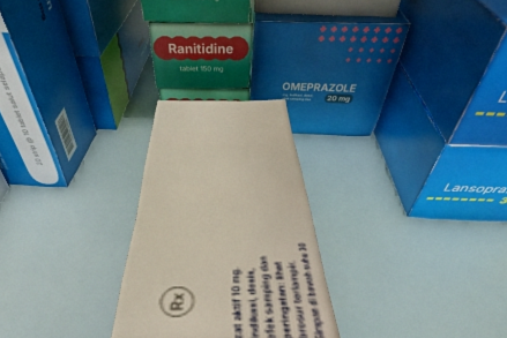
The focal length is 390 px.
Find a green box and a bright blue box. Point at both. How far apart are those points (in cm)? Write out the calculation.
Green box: at (194, 47), depth ≈ 24.7 cm
Bright blue box: at (442, 170), depth ≈ 21.4 cm
Gap in the image plane ≈ 16.1 cm
Depth gap = 24.7 - 21.4 = 3.3 cm
Distance = √(gap in the image plane² + depth gap²) = √(16.1² + 3.3²) = 16.4 cm
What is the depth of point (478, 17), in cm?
17.7
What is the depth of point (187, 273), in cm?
14.5
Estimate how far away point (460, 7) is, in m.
0.19
